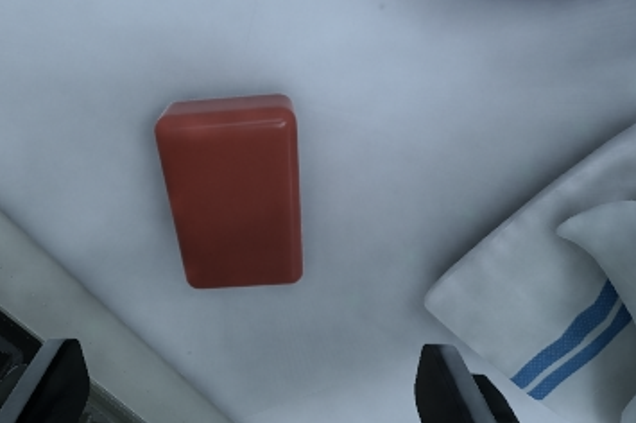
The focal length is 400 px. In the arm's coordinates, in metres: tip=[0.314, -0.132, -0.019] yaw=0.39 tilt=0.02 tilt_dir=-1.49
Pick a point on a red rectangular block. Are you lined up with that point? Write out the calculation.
Red rectangular block: pixel (226, 172)
Where the gripper would land: (257, 188)
Offset right in the picture ≈ -0.014 m
Offset up in the picture ≈ 0.008 m
Picture right, in the arm's axes = (cos(yaw), sin(yaw)) = (cos(0.39), sin(0.39)) = (0.925, 0.380)
Picture up, in the arm's axes = (-sin(yaw), cos(yaw)) = (-0.380, 0.925)
Move = offset right · picture right + offset up · picture up = -0.014 · (0.925, 0.380) + 0.008 · (-0.380, 0.925) = (-0.016, 0.002) m
Goal = tip + move = (0.314, -0.132) + (-0.016, 0.002) = (0.298, -0.130) m
Distance to move = √((-0.016)² + 0.002²) = 0.016 m
Lined up (within 0.02 m)? 0.016 < 0.02, so yes
